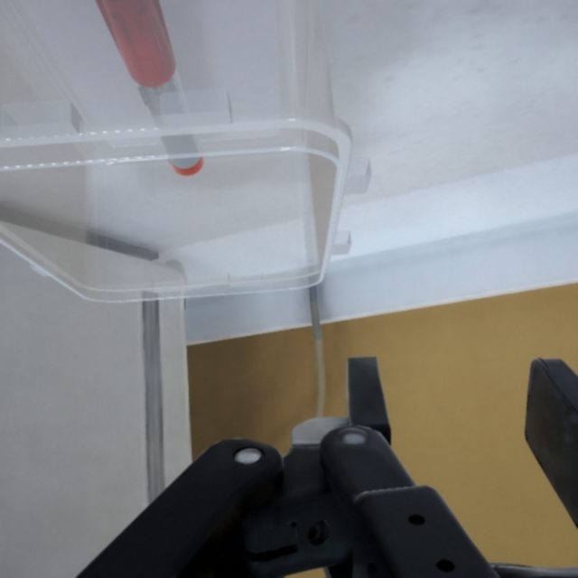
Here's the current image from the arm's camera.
Q1. so is the thin bent cord left of the tool tip or what
A1. Yep.

Q2. Does the direction the gripper faces take it within 5cm of point <564, 99>?
A2. Nope.

Q3. You're looking through the wrist camera. How would you move to aim straight at point <576, 124>?
A3. 10.8cm to the right; 4.9cm up.

Q4. I need to know whether point <72, 573> is less than 20cm from the hand's fingertips.
A4. Nope.

Q5. In the direction the gripper is pointing, how far off is the thin bent cord?
A5. Roughly 41.5cm.

Q6. By how much should the gripper move forward to bring its tips level with point <576, 124>?
A6. Roughly 22.9cm.

